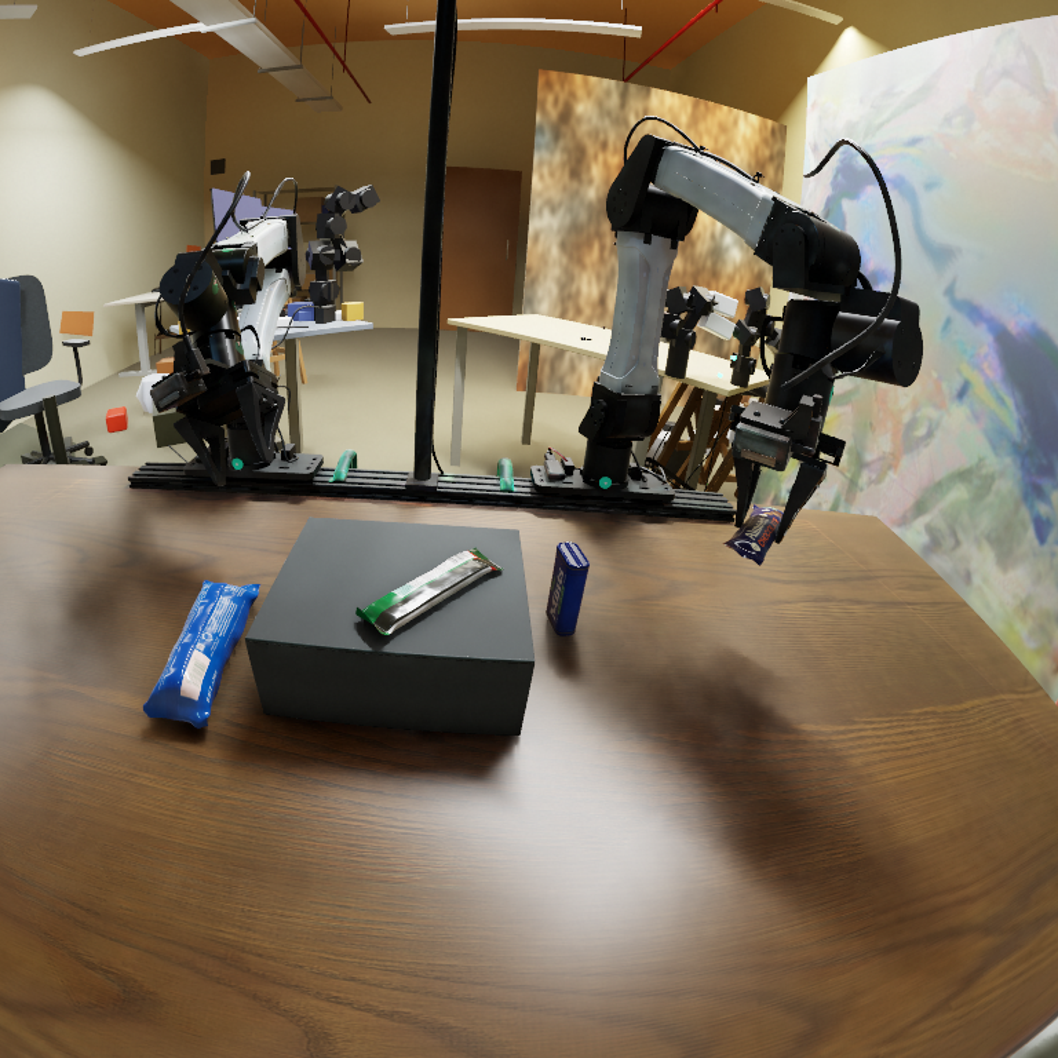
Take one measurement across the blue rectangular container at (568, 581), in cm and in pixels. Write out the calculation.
Actual span ≈ 8.9 cm
Opposite edges: (559, 636), (575, 543)
Apparent span = sqrt((575 - 559)^2 + (636 - 543)^2) = 94 px
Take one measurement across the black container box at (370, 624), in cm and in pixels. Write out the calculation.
Actual span ≈ 20.0 cm
Opposite edges: (256, 617), (531, 634)
Apparent span = sqrt((531 - 256)^2 + (634 - 617)^2) = 276 px
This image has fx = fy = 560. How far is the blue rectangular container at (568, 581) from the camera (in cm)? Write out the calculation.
Distance = focal length * actual span / apparent span = 560 * 8.9 / 94 = 53.0 cm
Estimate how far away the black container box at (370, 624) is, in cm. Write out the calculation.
Distance = focal length * actual span / apparent span = 560 * 20.0 / 276 = 40.6 cm
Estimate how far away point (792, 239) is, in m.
0.343
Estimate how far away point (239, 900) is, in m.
0.267
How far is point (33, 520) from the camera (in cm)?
64.5
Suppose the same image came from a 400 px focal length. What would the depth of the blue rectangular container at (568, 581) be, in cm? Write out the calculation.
Distance = focal length * actual span / apparent span = 400 * 8.9 / 94 = 37.9 cm
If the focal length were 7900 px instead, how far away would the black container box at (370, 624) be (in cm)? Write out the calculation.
Distance = focal length * actual span / apparent span = 7900 * 20.0 / 276 = 572.5 cm
